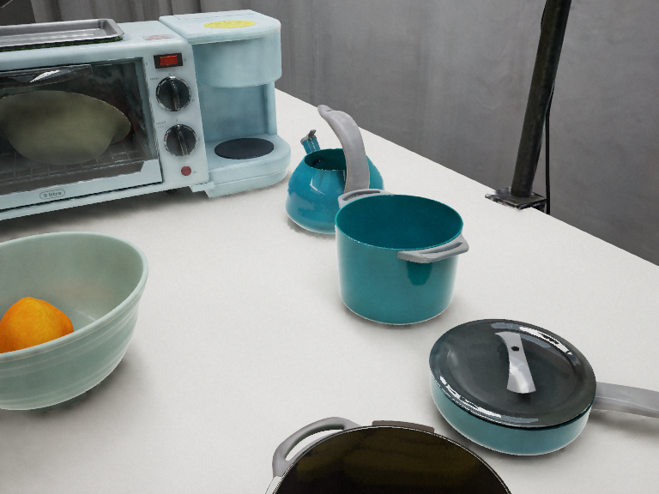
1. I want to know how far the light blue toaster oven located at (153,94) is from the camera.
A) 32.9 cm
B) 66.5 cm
B
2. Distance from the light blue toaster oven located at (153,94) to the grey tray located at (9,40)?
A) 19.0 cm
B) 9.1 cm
A
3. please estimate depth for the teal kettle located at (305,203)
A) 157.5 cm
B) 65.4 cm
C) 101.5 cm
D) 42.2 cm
B
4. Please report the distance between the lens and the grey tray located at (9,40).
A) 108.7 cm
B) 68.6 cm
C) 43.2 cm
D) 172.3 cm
B
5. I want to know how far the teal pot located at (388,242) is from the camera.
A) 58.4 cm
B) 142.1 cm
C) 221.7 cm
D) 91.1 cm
A
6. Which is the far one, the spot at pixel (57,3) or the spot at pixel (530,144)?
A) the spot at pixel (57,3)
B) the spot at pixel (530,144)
A
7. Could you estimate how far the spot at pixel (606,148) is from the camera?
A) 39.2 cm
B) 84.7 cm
B
